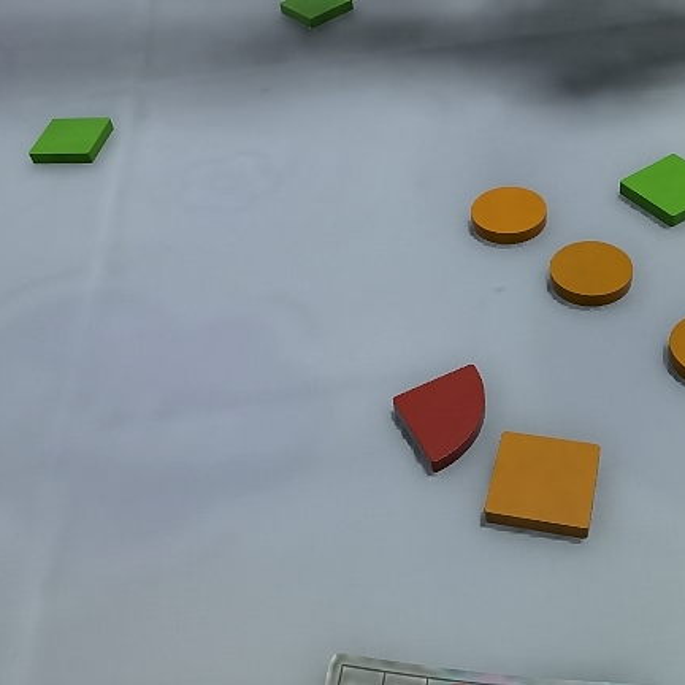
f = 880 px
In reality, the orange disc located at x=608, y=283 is 2.6cm wide.
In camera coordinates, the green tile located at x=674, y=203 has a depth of 29.2cm.
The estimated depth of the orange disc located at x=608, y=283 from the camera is 26.9cm.
